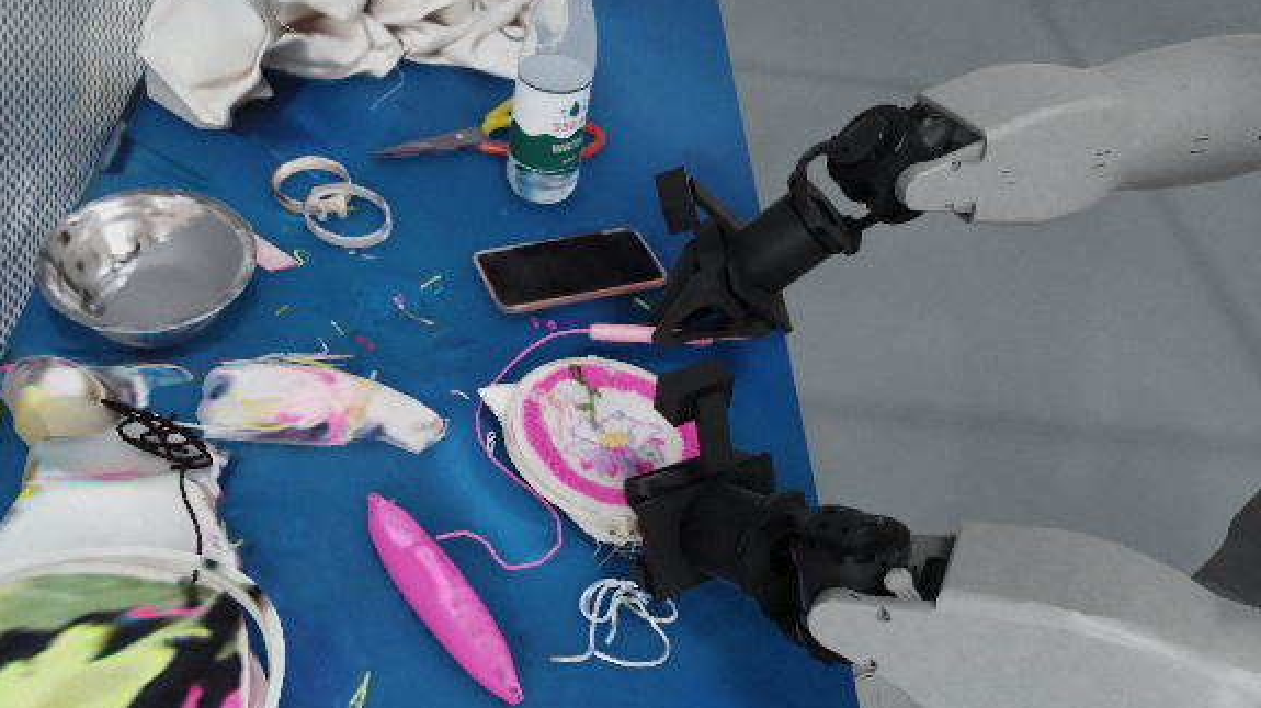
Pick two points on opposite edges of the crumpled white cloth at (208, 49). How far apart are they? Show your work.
Physical size: about 12.8 cm
Edge pixels: (138, 49), (267, 49)
Size in the image = 267 - 138 = 129 px
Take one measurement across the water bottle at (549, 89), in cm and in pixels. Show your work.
Physical size: about 6.5 cm
Edge pixels: (515, 85), (589, 94)
Size in the image = sqrt((589 - 515)^2 + (94 - 85)^2) = 75 px
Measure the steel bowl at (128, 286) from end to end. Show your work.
Physical size: about 15.6 cm
Edge pixels: (35, 267), (254, 267)
Size in the image = 254 - 35 = 219 px
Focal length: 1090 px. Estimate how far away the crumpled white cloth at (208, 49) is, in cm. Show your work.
Depth = focal length * physical size / size in the image = 1090 * 12.8 / 129 = 108.2 cm
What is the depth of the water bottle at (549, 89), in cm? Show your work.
Depth = focal length * physical size / size in the image = 1090 * 6.5 / 75 = 94.5 cm
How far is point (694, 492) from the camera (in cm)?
66.7
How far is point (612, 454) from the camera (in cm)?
80.0
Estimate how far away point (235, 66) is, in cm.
105.6
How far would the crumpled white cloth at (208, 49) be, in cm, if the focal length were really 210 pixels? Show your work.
Depth = focal length * physical size / size in the image = 210 * 12.8 / 129 = 20.8 cm
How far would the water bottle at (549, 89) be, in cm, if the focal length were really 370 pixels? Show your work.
Depth = focal length * physical size / size in the image = 370 * 6.5 / 75 = 32.1 cm
